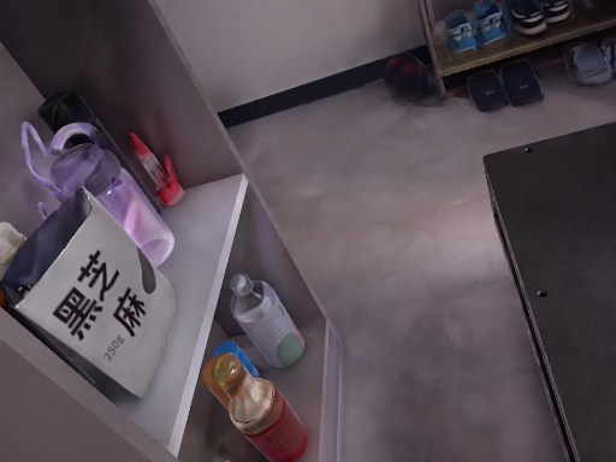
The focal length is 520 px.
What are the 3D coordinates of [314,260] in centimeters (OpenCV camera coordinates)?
(1.7, 7.6, 132.7)

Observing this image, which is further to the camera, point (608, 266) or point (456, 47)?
point (456, 47)

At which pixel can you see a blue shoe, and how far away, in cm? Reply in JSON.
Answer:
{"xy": [489, 22], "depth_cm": 148.8}

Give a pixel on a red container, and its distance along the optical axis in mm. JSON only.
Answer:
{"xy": [276, 437], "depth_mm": 787}

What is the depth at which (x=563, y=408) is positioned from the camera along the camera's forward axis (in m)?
0.46

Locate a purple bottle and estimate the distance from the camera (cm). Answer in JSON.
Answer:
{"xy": [82, 159], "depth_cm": 61.2}

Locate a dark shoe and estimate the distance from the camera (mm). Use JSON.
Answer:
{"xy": [480, 92], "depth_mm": 1525}

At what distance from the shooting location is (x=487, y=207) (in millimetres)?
1240

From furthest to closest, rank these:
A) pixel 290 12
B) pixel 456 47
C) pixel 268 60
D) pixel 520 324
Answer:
1. pixel 268 60
2. pixel 290 12
3. pixel 456 47
4. pixel 520 324

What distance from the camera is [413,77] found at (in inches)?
66.08

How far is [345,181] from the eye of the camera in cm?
153.1

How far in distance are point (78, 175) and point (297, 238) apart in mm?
847

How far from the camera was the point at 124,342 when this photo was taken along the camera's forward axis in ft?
1.75

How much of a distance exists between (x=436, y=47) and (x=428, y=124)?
0.816 ft

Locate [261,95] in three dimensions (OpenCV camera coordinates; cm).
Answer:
(-18.1, -52.8, 201.7)

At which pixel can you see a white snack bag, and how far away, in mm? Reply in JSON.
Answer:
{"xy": [57, 282], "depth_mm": 478}

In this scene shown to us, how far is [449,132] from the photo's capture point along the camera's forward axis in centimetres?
151.8

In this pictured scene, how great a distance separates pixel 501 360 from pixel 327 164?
871 millimetres

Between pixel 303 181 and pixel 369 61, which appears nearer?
pixel 303 181

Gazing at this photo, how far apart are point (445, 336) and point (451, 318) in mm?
45

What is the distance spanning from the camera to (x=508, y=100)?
1.51 m

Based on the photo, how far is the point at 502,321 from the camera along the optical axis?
1002mm

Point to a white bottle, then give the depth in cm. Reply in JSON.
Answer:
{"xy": [276, 323], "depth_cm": 92.1}
